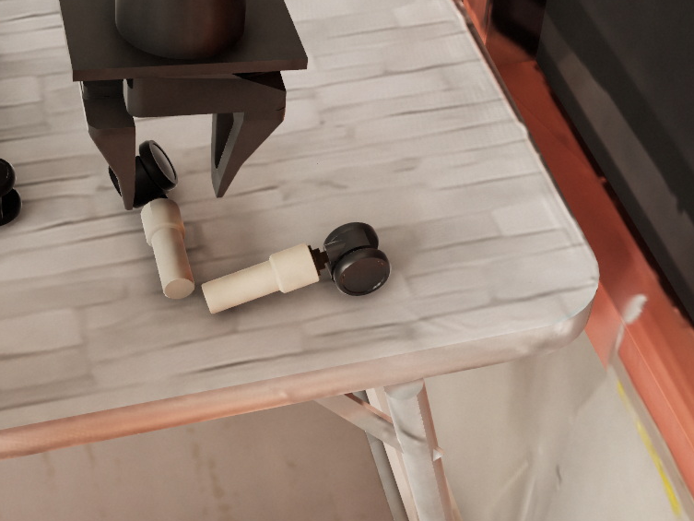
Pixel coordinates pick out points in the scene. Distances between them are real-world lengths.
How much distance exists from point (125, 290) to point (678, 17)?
31.3 centimetres

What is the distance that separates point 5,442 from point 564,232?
30.6 cm

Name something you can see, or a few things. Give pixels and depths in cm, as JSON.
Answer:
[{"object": "caster wheel", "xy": [349, 273], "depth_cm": 63.9}]

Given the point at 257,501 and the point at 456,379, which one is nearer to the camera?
the point at 456,379

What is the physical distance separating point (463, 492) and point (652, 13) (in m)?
0.483

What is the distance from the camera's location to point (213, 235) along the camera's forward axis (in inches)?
26.91

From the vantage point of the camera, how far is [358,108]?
76.2 cm

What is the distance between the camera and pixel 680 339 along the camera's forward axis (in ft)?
2.233

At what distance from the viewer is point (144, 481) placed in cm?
114.2

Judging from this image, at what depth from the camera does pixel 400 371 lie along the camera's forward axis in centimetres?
63.9

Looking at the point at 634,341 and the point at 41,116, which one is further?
the point at 41,116

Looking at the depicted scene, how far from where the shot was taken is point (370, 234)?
65.2 cm

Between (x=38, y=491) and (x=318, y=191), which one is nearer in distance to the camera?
(x=318, y=191)

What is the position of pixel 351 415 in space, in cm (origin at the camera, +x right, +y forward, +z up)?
(0.2, 67.1, -8.0)

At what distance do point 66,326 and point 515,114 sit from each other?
0.294m

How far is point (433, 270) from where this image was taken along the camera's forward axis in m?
0.669

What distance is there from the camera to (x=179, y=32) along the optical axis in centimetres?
54.7

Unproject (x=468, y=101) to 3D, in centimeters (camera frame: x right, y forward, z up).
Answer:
(7.2, 77.0, 9.4)
